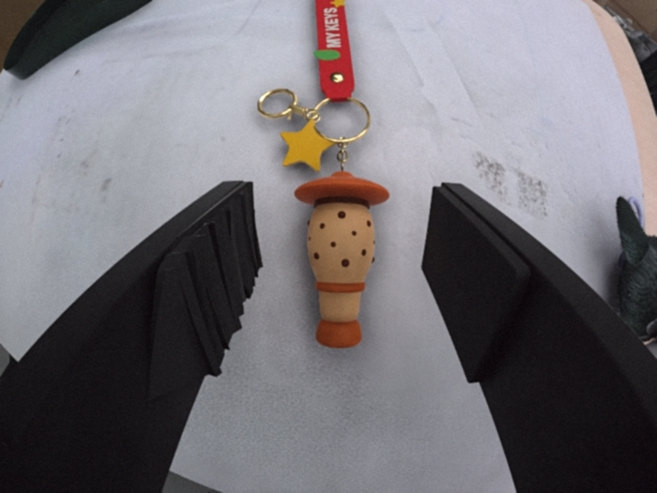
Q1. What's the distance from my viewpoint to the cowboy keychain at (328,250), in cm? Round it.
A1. 10cm

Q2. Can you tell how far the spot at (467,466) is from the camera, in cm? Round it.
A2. 12cm

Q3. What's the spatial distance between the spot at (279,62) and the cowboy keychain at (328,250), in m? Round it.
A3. 0.12m

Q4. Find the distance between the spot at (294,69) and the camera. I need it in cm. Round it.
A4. 14cm

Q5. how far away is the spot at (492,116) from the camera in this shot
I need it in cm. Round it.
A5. 14cm

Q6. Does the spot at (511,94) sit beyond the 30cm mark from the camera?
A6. No

